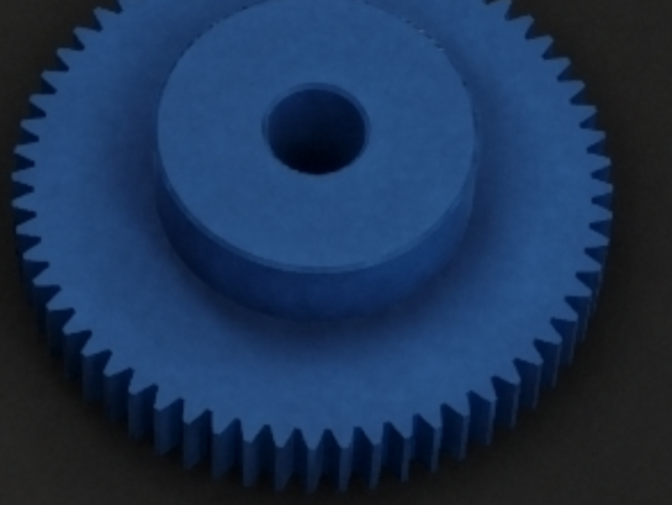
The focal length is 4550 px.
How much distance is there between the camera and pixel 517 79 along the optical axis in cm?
48.1

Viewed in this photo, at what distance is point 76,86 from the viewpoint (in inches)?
18.83

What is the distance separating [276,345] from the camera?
463 mm

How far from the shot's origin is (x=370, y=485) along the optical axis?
46.6 cm

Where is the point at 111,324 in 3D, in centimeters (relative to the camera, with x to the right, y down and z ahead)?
(-2.3, 0.7, 46.4)

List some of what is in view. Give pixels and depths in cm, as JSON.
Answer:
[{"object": "large blue gear", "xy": [363, 189], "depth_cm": 46.1}]

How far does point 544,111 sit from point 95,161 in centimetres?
4.8

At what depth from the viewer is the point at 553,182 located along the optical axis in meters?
0.474

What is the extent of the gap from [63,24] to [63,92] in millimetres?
18

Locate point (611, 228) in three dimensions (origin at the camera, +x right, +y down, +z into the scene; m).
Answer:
(0.029, -0.003, 0.483)

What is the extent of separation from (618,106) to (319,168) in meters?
0.034

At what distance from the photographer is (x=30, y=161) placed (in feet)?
1.555

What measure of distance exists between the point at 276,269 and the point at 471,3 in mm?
45

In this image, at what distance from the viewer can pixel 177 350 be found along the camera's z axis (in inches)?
18.21

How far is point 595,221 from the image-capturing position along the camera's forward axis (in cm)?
47.2
